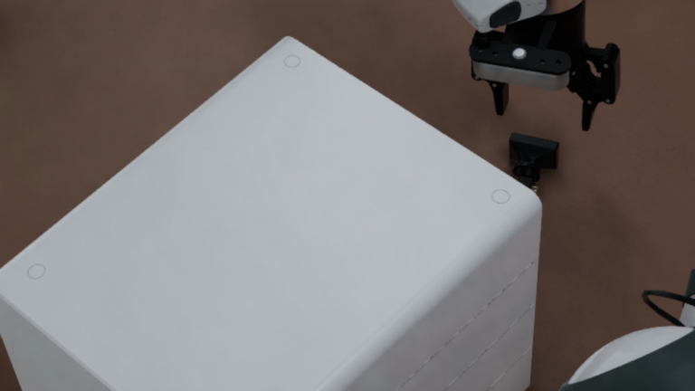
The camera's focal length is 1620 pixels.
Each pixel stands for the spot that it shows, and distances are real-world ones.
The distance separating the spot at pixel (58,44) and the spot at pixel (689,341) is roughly 4.0 ft.
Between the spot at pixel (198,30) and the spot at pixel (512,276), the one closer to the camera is the spot at pixel (512,276).
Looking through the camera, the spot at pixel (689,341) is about 2.5 ft away.
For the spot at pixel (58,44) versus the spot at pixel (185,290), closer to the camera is the spot at pixel (185,290).
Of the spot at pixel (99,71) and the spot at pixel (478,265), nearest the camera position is the spot at pixel (478,265).
